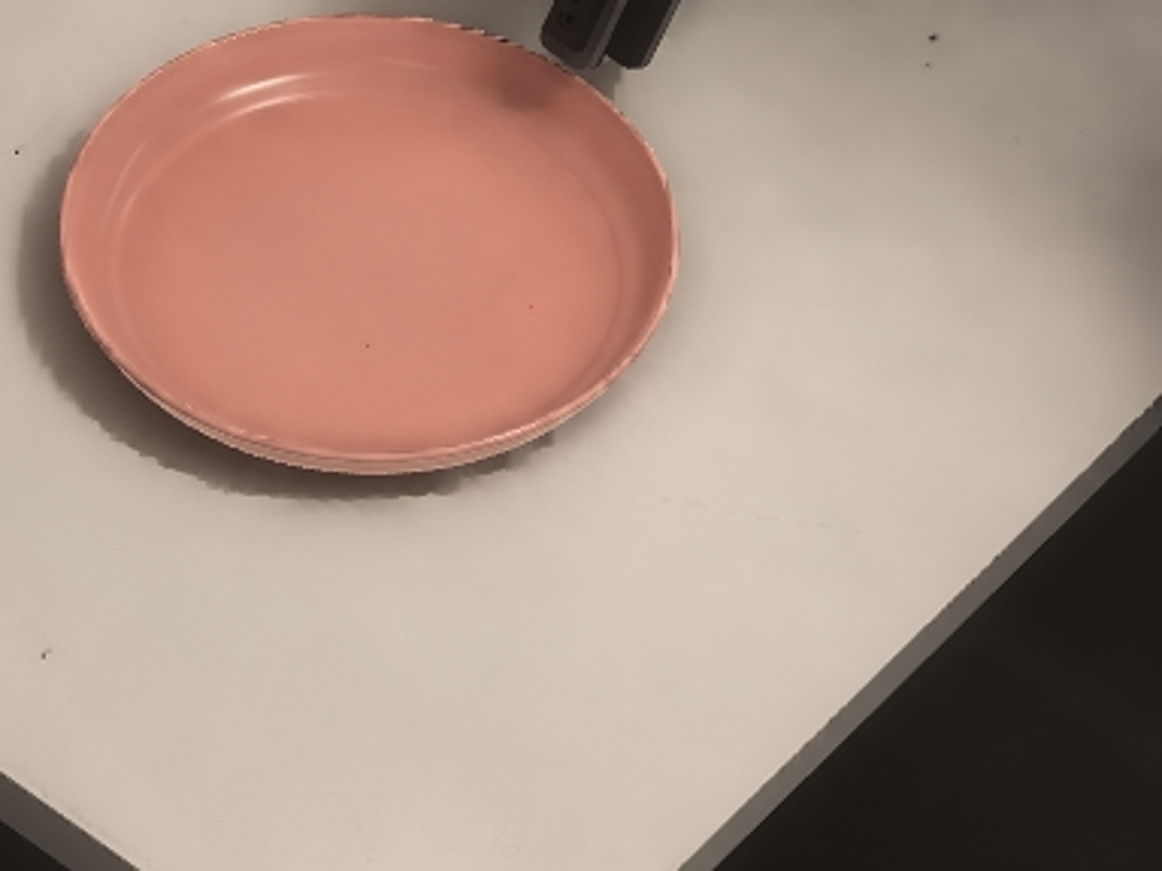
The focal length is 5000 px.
**Tell me the width of the pink plate in the real world.
A) 0.20 m
B) 0.30 m
C) 0.13 m
D) 0.46 m**
A

**Give me the range from the camera to the pink plate.
A) 2.73 m
B) 1.63 m
C) 4.55 m
D) 0.98 m**
B

